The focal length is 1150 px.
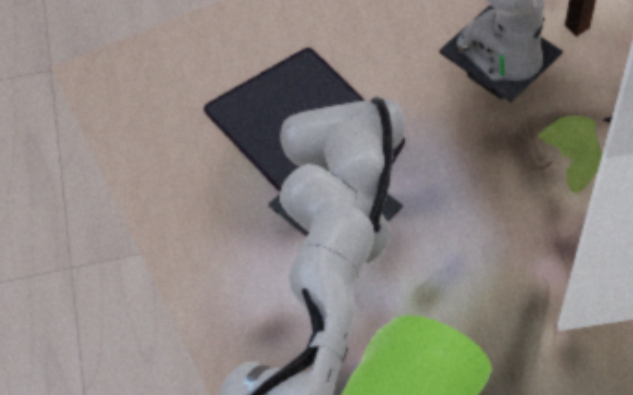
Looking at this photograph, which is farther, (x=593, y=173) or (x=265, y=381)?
(x=593, y=173)

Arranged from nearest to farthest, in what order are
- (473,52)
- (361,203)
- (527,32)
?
(361,203) → (527,32) → (473,52)

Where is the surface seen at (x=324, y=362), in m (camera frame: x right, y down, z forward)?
(0.013, 0.262, 1.826)

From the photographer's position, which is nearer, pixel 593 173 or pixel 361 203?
pixel 361 203

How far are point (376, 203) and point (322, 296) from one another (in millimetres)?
250

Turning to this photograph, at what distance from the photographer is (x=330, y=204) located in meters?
2.007

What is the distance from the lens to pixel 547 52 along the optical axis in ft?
9.434

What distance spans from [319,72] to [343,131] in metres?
0.831

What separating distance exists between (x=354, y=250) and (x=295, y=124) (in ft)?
1.545

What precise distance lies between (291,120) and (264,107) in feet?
2.065

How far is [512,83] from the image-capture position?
2.831m

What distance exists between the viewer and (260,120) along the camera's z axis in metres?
2.947

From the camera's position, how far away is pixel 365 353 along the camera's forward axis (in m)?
2.521

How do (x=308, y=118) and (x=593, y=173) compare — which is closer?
(x=308, y=118)

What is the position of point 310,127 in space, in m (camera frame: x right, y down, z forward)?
(-0.013, -0.141, 2.328)

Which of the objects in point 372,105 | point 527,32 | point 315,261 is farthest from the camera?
point 527,32

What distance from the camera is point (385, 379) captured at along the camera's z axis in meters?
2.375

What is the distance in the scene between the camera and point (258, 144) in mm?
2909

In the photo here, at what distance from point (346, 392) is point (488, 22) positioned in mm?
993

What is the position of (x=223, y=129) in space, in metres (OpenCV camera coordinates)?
(-0.233, -0.172, 2.938)

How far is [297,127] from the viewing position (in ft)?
7.653

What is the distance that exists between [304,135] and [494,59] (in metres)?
0.711

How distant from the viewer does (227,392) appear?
6.010ft
